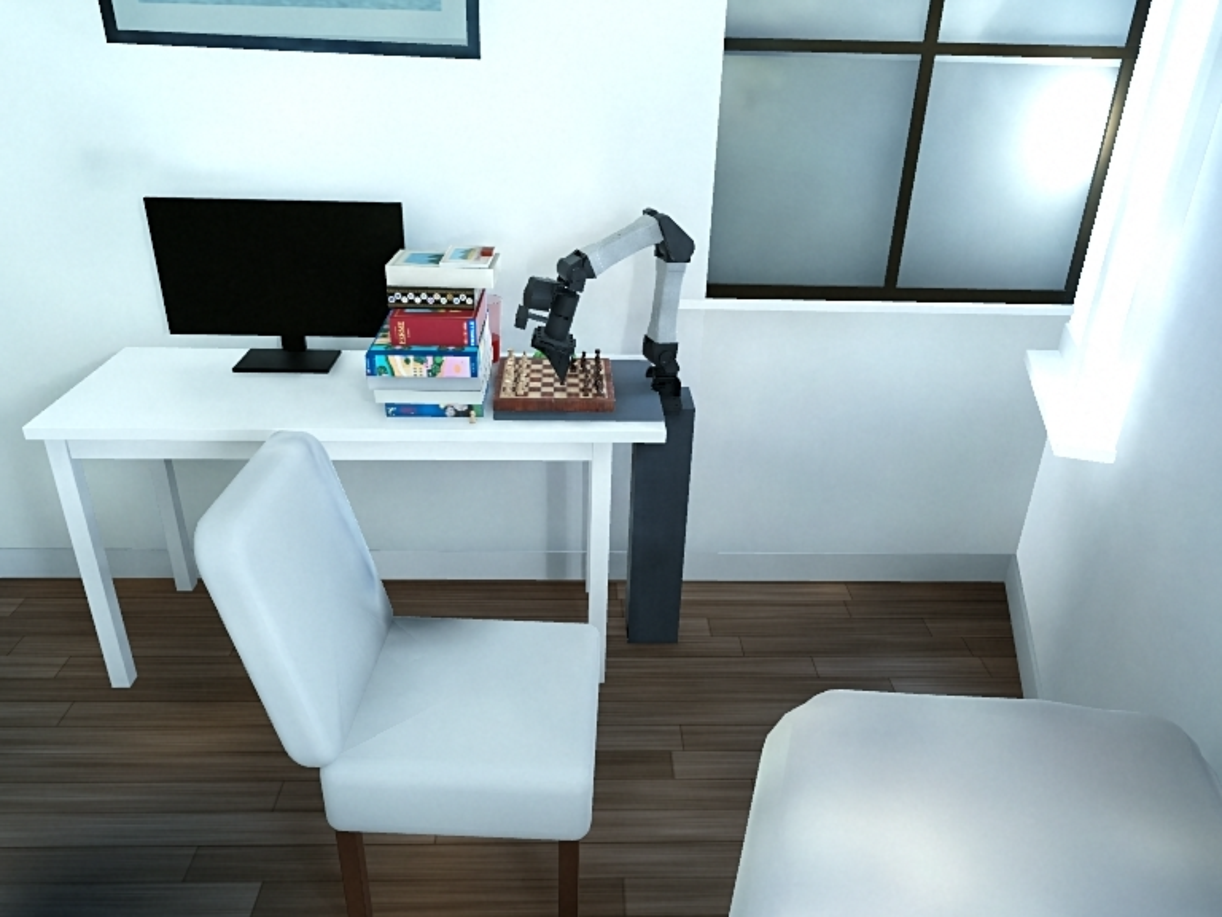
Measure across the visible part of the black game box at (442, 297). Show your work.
True span ≈ 20.4 cm
Endpoints: (386, 296), (478, 299)
Apparent span = √((478 - 386)² + (299 - 296)²) = 92 px
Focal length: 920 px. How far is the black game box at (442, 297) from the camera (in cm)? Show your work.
Depth = focal length × true span / apparent span = 920 × 20.4 / 92 = 204.0 cm
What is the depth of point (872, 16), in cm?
218.8
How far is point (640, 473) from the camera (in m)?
2.308
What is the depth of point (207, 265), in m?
2.291
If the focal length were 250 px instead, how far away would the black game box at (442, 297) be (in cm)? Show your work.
Depth = focal length × true span / apparent span = 250 × 20.4 / 92 = 55.4 cm
